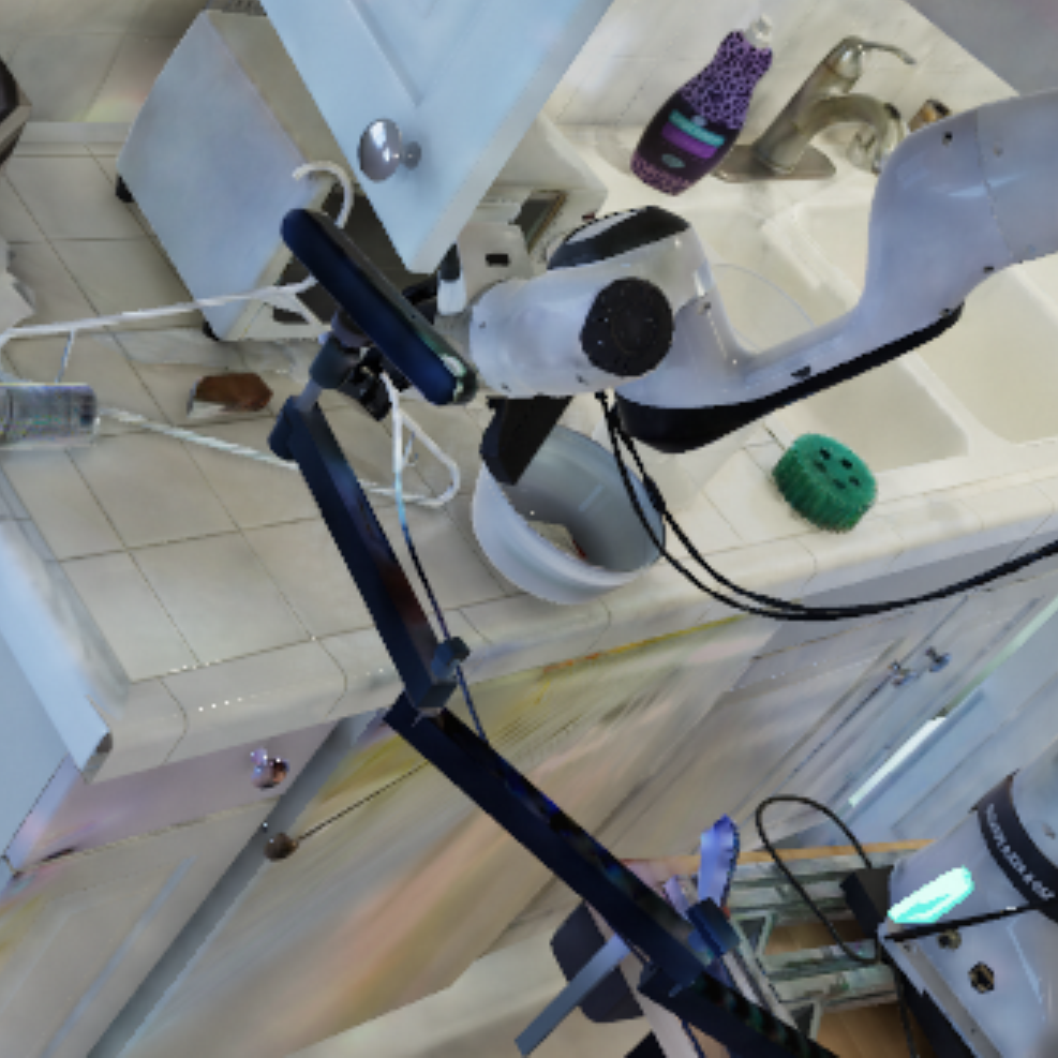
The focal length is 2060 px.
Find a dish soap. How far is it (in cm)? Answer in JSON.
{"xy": [702, 127], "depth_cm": 233.7}
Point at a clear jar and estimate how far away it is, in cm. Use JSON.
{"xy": [36, 422], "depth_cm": 154.9}
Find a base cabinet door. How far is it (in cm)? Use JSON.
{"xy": [72, 950], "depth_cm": 172.7}
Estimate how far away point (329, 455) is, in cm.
139.5
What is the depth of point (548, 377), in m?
1.433
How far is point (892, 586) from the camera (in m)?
2.264
